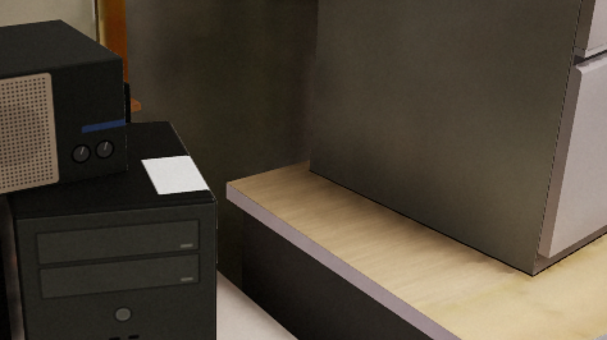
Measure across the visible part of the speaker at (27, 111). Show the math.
Physical size: about 20.1 cm
Edges: (17, 24), (37, 188)
Apparent size = sqrt((37 - 17)^2 + (188 - 24)^2) = 165 px
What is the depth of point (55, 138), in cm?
130.1
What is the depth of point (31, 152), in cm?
129.3
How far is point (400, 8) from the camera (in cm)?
165.7
